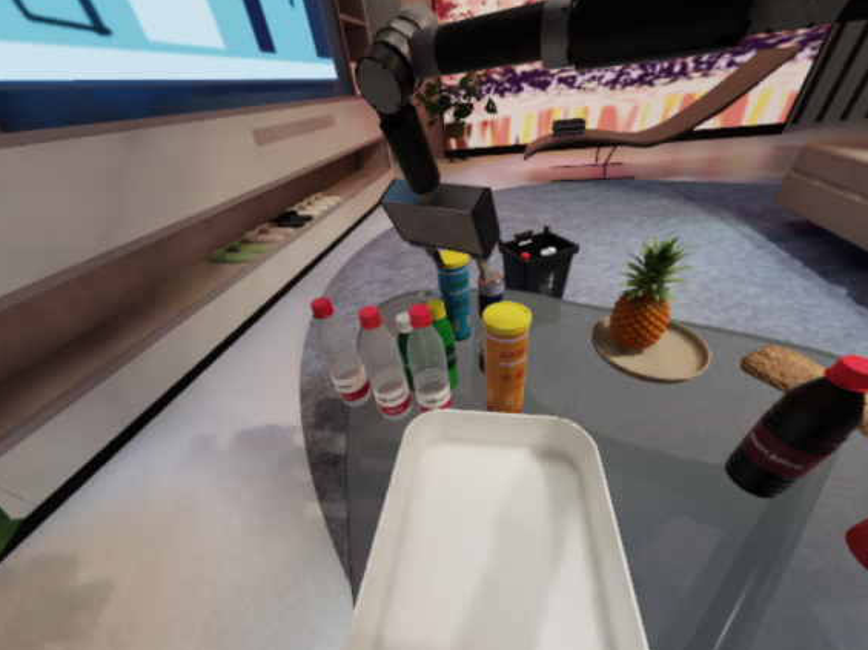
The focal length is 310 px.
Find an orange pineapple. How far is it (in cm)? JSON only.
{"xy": [650, 314], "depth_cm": 55.9}
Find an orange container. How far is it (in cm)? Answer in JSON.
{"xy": [498, 381], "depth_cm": 49.0}
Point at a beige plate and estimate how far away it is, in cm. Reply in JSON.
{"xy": [673, 363], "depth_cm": 59.3}
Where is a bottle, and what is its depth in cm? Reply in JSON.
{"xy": [421, 344], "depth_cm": 44.6}
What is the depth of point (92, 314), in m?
1.22
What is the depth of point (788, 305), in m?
1.27
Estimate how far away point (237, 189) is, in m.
1.46
